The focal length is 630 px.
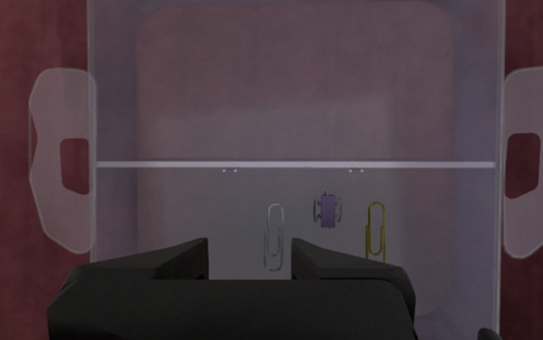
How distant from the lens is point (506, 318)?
0.27m

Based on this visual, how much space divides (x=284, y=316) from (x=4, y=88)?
0.20m

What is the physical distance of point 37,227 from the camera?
278 millimetres

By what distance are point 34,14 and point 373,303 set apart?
219mm

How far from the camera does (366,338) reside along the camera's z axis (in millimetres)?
110

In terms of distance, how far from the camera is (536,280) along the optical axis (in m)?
0.27

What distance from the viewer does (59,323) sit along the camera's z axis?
120 mm

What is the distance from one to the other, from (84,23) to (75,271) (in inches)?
6.59

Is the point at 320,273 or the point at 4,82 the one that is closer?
the point at 320,273

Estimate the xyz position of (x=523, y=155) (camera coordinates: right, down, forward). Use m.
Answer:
(0.107, -0.006, 0.266)

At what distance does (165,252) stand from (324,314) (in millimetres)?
56

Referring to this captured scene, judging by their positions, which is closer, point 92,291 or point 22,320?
point 92,291

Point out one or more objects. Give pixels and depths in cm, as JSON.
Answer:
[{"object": "purple binder clip", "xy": [330, 222], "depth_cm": 25.9}, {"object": "yellow paper clip", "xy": [369, 231], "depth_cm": 26.3}]

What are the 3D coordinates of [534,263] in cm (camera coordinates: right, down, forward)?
(11.3, 4.0, 27.0)

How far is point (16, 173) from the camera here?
276 mm

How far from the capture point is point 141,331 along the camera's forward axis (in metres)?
0.12

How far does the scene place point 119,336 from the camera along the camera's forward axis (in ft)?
0.39
